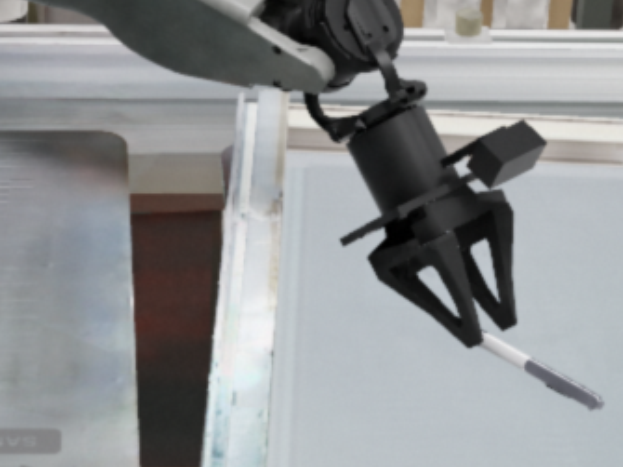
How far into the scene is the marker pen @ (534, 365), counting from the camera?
Depth: 5.0 ft.
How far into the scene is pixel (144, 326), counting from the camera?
Depth: 7.1 ft.
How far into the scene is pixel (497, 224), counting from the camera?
Depth: 5.1 ft.
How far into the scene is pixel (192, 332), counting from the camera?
Depth: 7.1 ft.
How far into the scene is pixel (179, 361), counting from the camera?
Depth: 7.1 ft.
